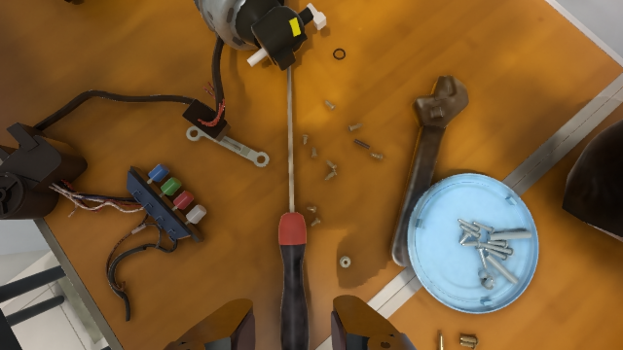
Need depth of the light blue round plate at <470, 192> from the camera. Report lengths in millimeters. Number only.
232
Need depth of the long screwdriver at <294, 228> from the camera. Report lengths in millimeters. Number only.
211
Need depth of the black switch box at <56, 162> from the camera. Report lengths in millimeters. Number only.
223
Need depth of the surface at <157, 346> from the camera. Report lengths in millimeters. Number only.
221
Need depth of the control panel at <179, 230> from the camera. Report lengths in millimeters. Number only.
222
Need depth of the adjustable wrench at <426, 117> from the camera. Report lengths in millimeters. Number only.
242
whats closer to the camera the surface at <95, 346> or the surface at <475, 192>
surface at <475, 192>
